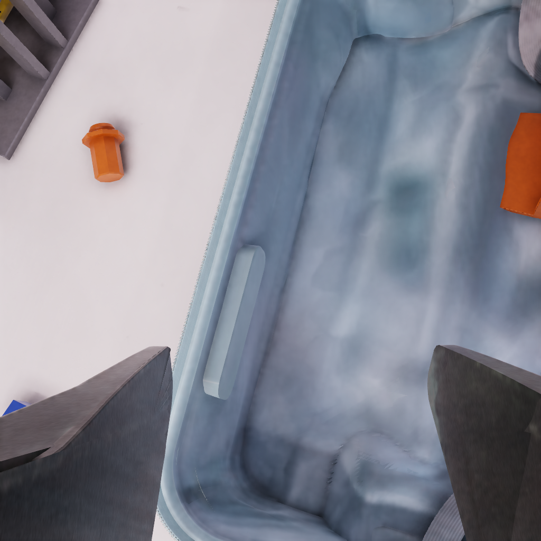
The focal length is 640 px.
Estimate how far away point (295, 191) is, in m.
0.466
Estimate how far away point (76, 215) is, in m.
0.535
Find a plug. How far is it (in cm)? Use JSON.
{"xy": [104, 134], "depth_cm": 51.6}
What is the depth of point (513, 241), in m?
0.437
